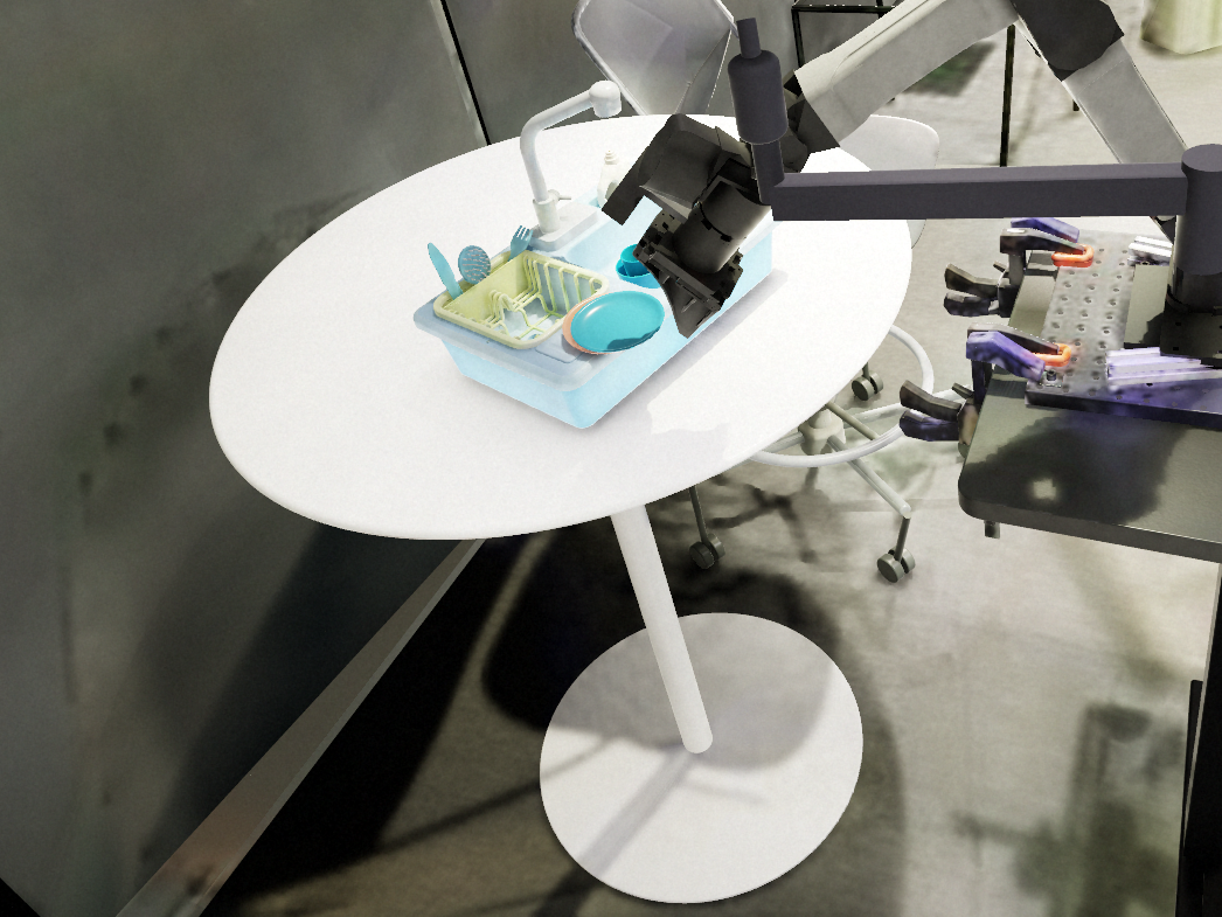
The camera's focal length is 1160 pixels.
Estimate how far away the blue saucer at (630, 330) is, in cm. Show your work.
True size ~ 10.0 cm
Edge pixels: (571, 333), (664, 310)
Size in pixels = sqrt((664 - 571)**2 + (333 - 310)**2) = 96 px
Depth = focal length * true size / size in pixels = 1160 * 10.0 / 96 = 120.8 cm
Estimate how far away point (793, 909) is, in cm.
188.8
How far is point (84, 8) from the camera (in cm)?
170.9
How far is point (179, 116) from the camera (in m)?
1.87
